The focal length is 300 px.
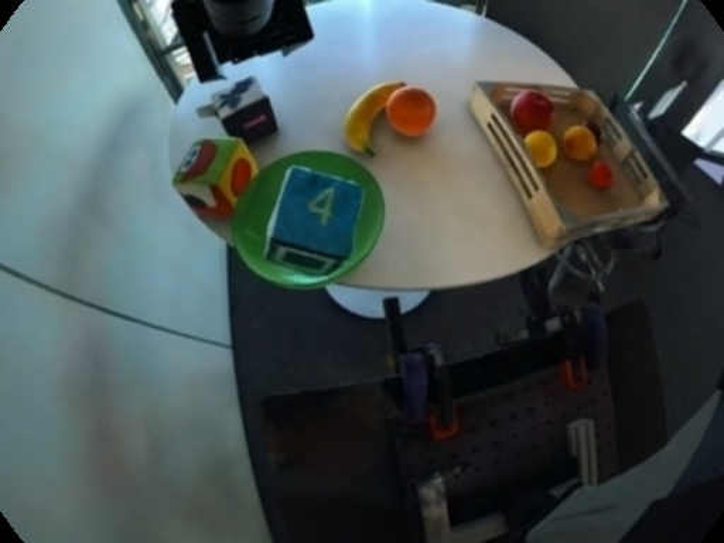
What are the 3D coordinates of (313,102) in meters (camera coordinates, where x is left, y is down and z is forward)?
(0.084, -0.290, 0.452)

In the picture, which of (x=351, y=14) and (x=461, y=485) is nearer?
(x=461, y=485)

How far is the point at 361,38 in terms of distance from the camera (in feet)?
1.75

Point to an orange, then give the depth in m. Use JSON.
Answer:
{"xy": [416, 106], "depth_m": 0.355}

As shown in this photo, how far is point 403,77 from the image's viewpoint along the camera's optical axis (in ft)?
1.55

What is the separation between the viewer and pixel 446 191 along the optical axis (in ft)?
1.25

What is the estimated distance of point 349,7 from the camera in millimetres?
610

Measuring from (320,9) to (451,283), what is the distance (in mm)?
839

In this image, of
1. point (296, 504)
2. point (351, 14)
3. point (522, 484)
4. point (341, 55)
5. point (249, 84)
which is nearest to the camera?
point (522, 484)

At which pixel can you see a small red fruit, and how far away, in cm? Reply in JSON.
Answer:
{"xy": [598, 170], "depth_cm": 34.6}

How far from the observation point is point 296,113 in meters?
0.44

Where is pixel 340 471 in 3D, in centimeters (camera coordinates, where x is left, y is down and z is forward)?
(2.5, 22.7, 28.7)

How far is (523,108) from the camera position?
0.36 m

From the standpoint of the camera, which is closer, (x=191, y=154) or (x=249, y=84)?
(x=191, y=154)

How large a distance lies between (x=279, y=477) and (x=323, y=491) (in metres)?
0.05

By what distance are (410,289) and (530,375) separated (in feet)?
0.62

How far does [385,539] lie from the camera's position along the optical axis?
9.98 inches

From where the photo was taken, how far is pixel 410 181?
0.39 meters

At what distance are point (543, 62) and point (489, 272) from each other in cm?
61.7

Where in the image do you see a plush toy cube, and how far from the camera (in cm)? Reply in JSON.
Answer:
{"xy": [317, 215], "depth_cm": 26.7}
